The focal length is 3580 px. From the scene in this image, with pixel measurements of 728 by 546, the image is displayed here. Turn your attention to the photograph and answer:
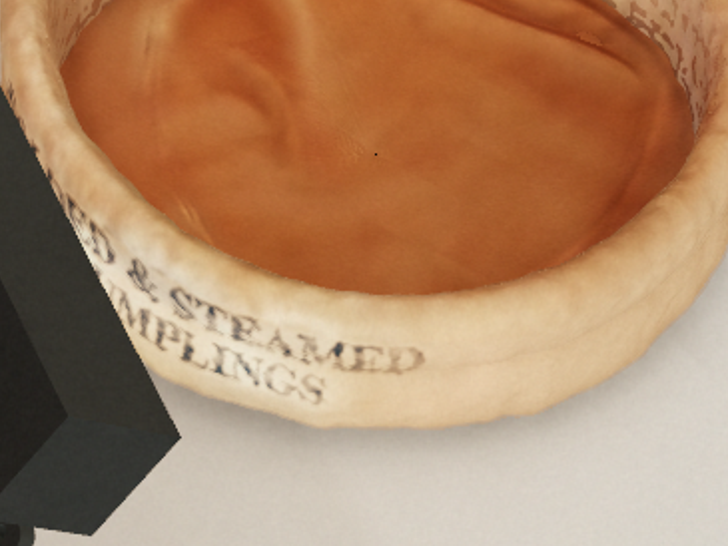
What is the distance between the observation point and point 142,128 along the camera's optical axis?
3.634 ft

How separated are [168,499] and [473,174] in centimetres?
14.6

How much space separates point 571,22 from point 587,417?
14.4 centimetres

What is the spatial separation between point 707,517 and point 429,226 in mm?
128

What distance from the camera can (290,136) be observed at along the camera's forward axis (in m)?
1.108

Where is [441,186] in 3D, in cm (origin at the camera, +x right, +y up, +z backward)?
(2.4, 2.7, -110.5)

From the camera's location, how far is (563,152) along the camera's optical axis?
1114 mm

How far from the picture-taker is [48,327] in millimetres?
576

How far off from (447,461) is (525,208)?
0.092m

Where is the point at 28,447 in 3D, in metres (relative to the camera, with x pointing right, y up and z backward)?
(-0.053, -0.028, -0.565)

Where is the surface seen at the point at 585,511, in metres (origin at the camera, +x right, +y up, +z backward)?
(0.065, -0.070, -1.045)

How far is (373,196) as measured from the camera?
3.613 ft

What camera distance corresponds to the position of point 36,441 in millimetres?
564

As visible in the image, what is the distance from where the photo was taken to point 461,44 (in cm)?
113.6

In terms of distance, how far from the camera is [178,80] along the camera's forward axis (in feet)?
3.675

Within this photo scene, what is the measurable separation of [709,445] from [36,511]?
50.6 cm

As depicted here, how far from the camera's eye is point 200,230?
3.571ft
